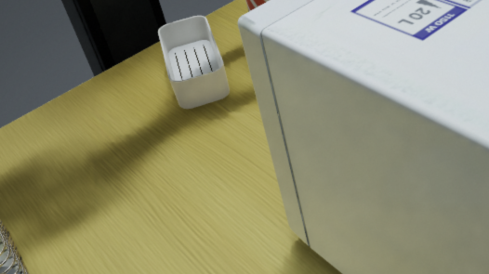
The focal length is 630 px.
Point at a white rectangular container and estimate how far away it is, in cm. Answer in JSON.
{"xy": [194, 89], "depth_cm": 80.3}
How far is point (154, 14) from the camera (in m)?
1.183
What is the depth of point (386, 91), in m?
0.364
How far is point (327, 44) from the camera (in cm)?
41.4
